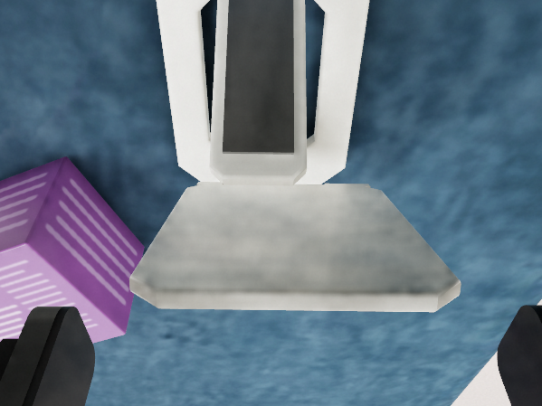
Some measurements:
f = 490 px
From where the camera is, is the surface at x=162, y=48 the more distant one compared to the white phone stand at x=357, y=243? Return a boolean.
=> True
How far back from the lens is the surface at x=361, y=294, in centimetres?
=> 9.8 cm.
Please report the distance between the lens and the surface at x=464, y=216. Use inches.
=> 8.9 in.
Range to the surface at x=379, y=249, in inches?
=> 4.7 in.
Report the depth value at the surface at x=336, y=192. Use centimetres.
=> 17.0 cm.
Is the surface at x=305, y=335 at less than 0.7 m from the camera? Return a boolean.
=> True
